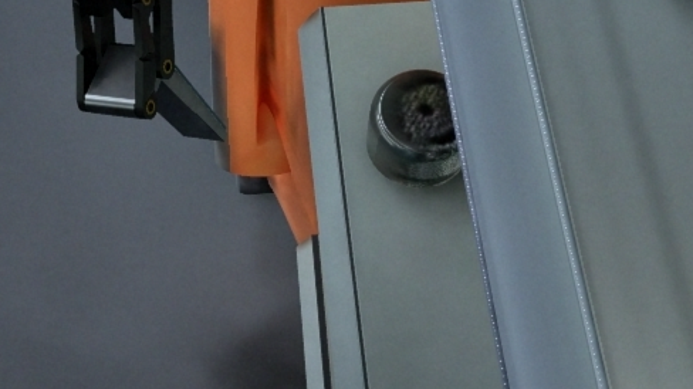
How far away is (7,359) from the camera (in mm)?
1824

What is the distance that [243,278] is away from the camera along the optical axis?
190.2 cm

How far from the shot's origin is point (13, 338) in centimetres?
183.9

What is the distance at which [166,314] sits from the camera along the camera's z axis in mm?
1869

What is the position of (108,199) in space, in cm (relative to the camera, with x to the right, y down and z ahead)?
(-36.3, 0.8, 194.7)

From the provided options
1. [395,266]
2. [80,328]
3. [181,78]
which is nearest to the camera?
[181,78]

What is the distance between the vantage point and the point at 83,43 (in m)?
0.54

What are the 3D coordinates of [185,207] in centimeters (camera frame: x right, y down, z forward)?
(-24.5, 2.1, 194.8)

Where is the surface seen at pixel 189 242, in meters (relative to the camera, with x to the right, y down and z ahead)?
(-0.236, 0.072, 1.923)

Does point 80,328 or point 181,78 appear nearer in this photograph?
point 181,78

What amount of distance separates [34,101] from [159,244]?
32.5 centimetres

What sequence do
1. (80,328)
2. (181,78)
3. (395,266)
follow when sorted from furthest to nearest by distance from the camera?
(80,328), (395,266), (181,78)

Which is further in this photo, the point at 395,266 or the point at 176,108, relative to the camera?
the point at 395,266

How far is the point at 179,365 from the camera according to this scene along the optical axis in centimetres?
183.6

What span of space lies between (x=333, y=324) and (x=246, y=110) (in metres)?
0.93

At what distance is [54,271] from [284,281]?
34.1cm

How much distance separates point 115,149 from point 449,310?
4.293ft

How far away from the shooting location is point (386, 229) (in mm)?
775

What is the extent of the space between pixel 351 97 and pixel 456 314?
15.7 cm

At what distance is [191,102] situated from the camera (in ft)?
1.87

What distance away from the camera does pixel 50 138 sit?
1.99m

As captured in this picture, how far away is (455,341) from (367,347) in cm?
5.1
